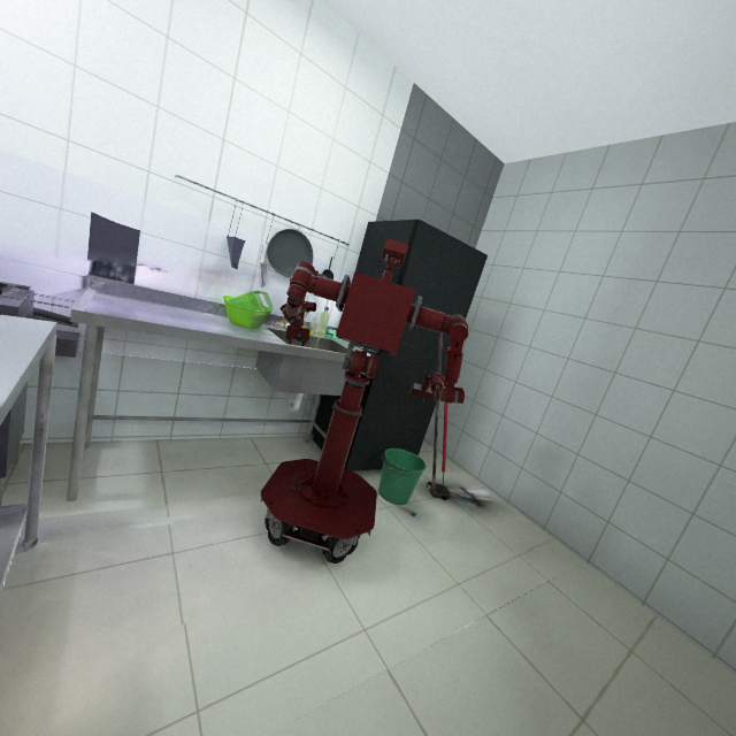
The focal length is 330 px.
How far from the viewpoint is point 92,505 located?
151.7 centimetres

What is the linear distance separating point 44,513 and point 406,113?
3065mm

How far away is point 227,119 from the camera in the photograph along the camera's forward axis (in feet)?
5.900

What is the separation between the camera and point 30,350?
0.851 m

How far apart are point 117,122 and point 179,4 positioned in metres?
0.620

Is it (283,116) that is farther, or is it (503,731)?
(283,116)

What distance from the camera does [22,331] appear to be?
3.118 ft

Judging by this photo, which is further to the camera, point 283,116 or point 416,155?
point 416,155

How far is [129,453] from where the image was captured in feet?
6.344

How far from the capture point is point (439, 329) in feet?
5.050

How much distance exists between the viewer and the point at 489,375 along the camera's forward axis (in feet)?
9.563

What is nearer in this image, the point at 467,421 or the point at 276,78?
the point at 276,78

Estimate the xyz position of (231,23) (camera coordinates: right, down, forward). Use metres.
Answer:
(-0.687, -1.736, 1.681)

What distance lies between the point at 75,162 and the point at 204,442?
1.642 m

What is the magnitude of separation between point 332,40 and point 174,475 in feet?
8.752

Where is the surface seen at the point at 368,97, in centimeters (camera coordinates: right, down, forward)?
(0.4, -176.4, 217.3)

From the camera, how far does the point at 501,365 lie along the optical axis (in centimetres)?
282.9
